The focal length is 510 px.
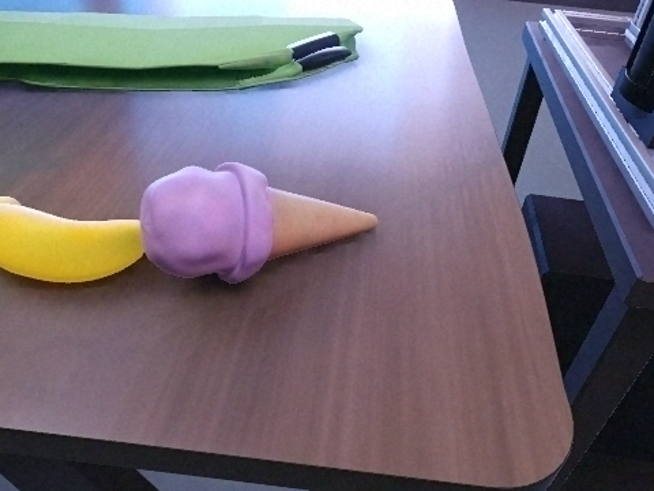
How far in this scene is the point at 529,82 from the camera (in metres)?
0.620

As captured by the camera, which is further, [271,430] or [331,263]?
[331,263]

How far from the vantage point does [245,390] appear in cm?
14.9

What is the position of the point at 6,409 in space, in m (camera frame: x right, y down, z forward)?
(-0.088, 0.045, 0.142)

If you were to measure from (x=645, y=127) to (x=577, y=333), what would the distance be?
0.349 metres

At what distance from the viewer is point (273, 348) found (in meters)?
0.161

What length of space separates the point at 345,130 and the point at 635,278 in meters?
0.171

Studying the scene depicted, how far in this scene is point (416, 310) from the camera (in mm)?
176

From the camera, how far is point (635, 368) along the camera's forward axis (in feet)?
1.012

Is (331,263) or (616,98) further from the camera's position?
(616,98)

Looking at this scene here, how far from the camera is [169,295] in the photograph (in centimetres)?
17.8

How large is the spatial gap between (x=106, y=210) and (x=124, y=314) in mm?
63

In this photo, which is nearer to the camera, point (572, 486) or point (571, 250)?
point (571, 250)

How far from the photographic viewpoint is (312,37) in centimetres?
34.0

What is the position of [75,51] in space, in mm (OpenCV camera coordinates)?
(-150, -116, 308)

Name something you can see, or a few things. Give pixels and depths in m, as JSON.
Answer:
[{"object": "green cloth", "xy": [0, 38], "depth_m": 0.315}, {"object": "yellow banana", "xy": [10, 243], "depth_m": 0.169}]

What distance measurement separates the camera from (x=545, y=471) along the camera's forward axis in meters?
0.133

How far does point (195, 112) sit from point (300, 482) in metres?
0.216
